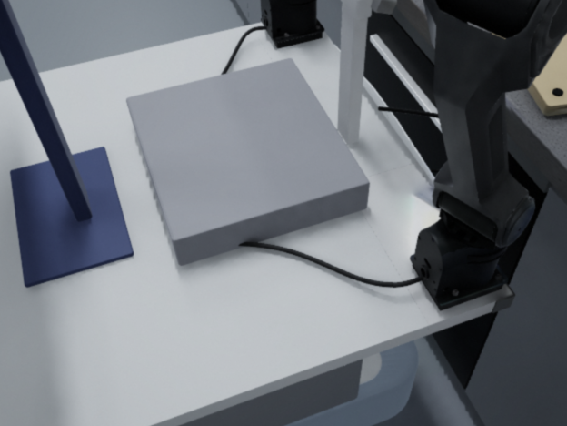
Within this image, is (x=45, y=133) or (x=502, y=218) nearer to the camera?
(x=502, y=218)

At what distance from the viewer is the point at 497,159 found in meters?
0.58

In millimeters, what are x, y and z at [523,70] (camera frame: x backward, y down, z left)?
(-448, -102, -172)

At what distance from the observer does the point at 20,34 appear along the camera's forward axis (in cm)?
68.9

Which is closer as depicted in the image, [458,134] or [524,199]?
[458,134]

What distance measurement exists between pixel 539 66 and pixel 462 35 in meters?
0.06

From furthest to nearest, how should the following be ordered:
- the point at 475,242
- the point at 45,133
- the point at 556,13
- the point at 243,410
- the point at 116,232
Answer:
the point at 243,410 > the point at 116,232 > the point at 45,133 > the point at 475,242 > the point at 556,13

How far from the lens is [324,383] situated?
1098mm

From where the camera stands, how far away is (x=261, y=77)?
0.98m

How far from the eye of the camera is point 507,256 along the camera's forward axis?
1012mm

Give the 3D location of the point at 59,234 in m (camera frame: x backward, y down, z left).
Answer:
(-0.851, 0.029, 0.301)

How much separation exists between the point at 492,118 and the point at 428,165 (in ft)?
2.27

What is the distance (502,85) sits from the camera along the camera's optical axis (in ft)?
1.54

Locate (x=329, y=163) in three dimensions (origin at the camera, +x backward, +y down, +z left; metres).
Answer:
(-0.855, -0.067, -0.063)

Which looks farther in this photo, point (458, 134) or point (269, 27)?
point (269, 27)

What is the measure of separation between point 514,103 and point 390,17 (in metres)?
0.40

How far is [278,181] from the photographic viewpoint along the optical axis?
836 millimetres

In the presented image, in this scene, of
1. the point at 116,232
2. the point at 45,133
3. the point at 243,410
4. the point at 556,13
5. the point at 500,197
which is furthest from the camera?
the point at 243,410

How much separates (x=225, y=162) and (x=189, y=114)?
0.12m

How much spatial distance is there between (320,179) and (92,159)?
13.86 inches

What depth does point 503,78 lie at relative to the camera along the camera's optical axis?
0.46 m

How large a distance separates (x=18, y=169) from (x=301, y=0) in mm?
529

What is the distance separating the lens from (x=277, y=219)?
0.82m
